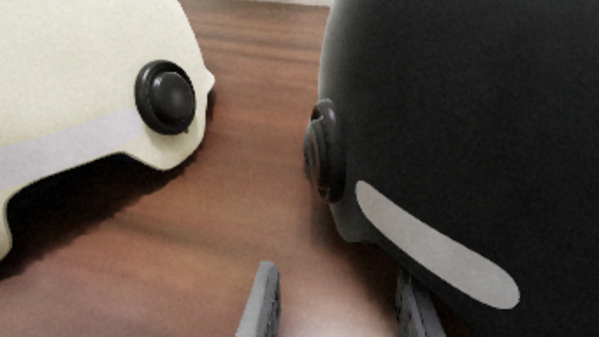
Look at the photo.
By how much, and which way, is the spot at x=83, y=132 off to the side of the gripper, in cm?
It's 10.8 centimeters left.
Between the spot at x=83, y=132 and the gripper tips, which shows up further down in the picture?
In the picture, the gripper tips appear further down.
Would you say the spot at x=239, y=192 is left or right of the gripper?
left
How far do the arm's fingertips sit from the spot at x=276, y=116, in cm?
About 14.6 centimeters from the spot at x=276, y=116.
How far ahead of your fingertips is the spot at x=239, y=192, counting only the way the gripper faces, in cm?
About 6.4 centimeters, forward only.
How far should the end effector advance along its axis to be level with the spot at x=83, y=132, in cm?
4.1 centimeters from the fingertips.
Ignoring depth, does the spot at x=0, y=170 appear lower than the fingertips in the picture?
No.
